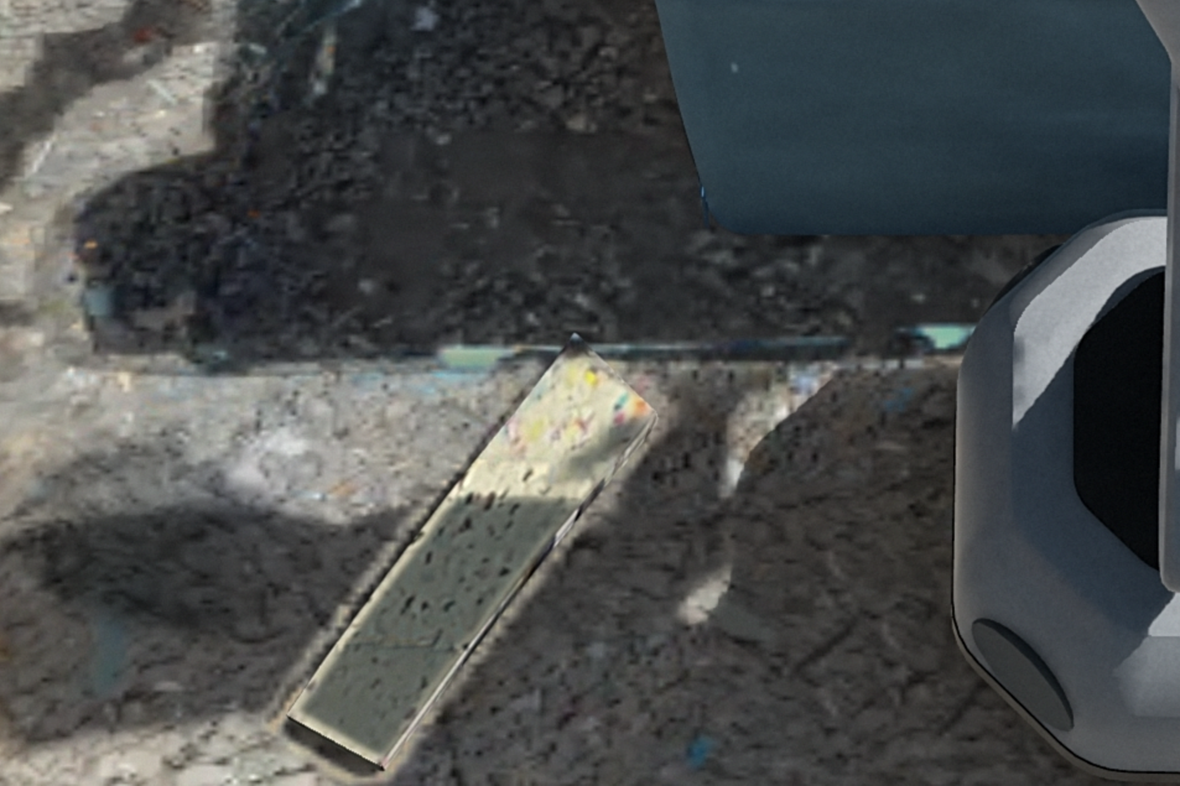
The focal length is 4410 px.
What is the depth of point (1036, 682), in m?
4.202
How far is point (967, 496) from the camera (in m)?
4.234
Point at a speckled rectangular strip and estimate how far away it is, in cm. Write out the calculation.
Pixel: (400, 647)
Edges: (330, 743), (617, 375)
Size in pixels = √((617 − 330)² + (743 − 375)²) = 467 px
Real size ≈ 47.9 cm
Distance = focal length × real size / size in pixels = 4410 × 47.9 / 467 = 452.3 cm
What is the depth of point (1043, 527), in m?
4.135
